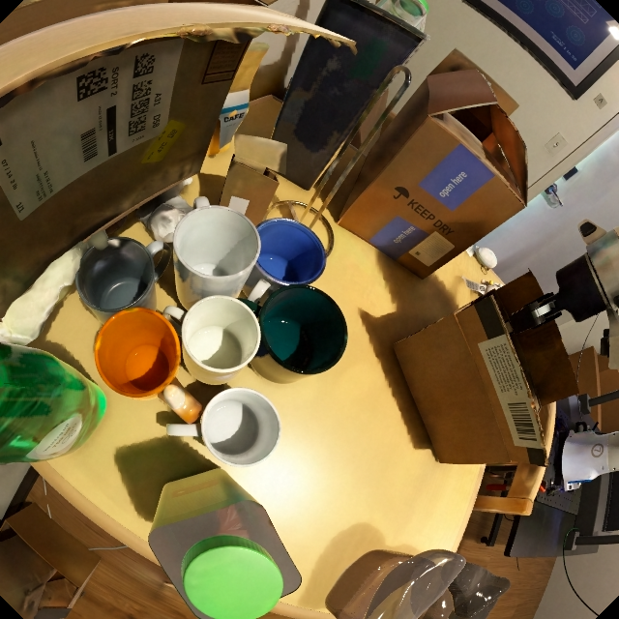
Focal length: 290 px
> If I drew a straight line from the large box at (406, 203) to the tall white mug at (215, 239), how long would it be?
about 30.1 cm
> Estimate depth: point (537, 382).
about 37.8 cm
> Tell me how far into the scene the tall white mug at (215, 239) sits, measured from the camera.
about 33.5 cm
> I'm trying to figure out if the large box at (406, 203) or point (93, 202) is closer to the camera. Which?
point (93, 202)
> Would you say point (542, 189) lies more than 200 cm from where the camera is? Write 1 for yes and 0 for no.
0
> Tell me the distance from the viewpoint to point (186, 454).
about 28.8 cm
> depth of point (21, 195)
about 12.1 cm
